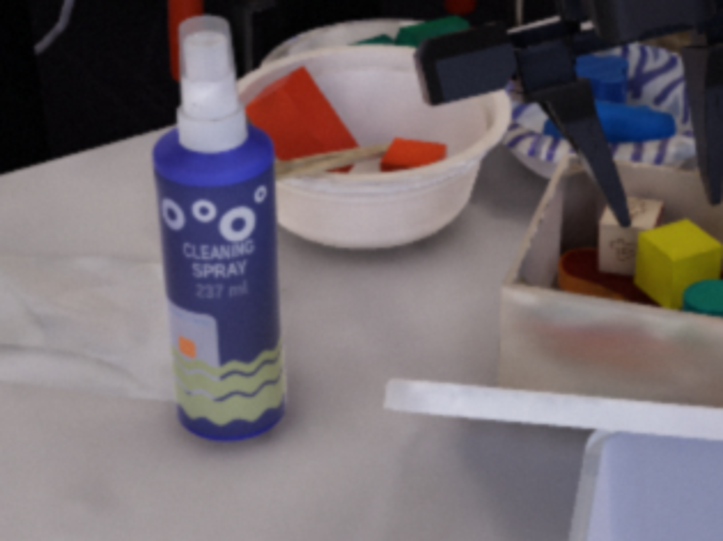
> depth from camera for the thin white sheet seen at x=67, y=310
Around 882 mm
> Please determine whether the point at x=675, y=138 is closer to the camera than the point at x=664, y=361.
No
> depth of the blue spray bottle seen at x=205, y=251
Around 741 mm
> At what distance from the camera does the point at x=597, y=328 appear?
Around 785 mm
> Which is closer to the camera if you compare the point at x=519, y=436 and the point at x=109, y=230?
The point at x=519, y=436
> Find out if the point at x=574, y=168 is farther than 2200 mm from the camera
No
> How far back from the lens is the point at x=370, y=301?
Around 893 mm
